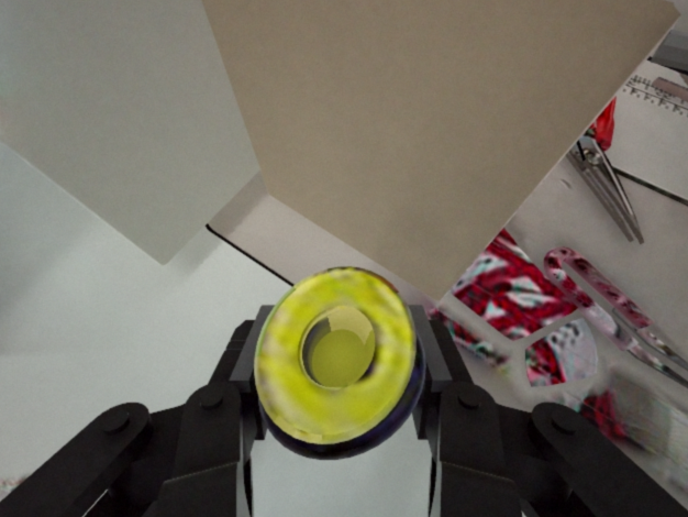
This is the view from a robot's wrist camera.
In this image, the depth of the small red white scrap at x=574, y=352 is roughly 17.2cm.
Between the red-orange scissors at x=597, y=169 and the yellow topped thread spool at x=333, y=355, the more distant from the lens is the red-orange scissors.
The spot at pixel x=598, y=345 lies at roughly 17.6cm from the camera.
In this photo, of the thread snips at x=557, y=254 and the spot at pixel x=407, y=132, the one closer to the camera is the spot at pixel x=407, y=132.
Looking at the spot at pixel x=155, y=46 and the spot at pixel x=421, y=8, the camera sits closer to the spot at pixel x=421, y=8.
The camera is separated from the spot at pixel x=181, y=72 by 11.6cm.
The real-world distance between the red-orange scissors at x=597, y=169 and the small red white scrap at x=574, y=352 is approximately 11.7cm.
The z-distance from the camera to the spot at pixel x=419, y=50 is 7.8cm.
